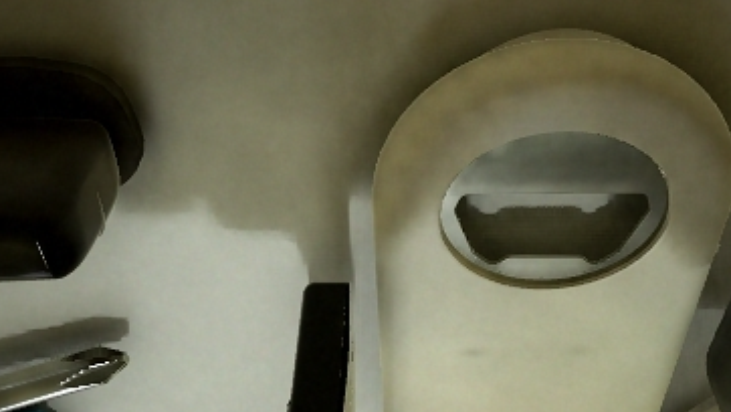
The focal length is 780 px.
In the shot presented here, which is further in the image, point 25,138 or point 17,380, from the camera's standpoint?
point 17,380

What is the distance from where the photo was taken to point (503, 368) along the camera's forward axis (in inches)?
5.07

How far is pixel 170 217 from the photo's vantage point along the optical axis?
0.12m

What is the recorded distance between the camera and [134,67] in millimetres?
104

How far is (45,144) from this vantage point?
97 mm

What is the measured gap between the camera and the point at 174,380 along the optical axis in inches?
5.87

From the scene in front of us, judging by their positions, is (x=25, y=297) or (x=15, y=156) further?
(x=25, y=297)

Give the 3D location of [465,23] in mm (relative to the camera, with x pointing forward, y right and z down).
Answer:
(98, 13, -23)

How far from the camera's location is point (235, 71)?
104 millimetres

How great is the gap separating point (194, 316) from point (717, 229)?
0.09m

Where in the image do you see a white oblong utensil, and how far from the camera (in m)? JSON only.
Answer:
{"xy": [532, 342], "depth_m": 0.124}

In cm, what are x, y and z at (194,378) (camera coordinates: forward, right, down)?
(14.8, -3.2, 3.3)

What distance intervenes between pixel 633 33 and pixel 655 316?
4.5cm

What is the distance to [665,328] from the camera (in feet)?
0.40

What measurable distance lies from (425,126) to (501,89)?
0.01 meters

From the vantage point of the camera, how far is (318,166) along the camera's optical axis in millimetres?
114

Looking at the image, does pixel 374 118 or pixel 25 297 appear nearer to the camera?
pixel 374 118

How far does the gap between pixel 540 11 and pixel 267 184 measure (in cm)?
4.7
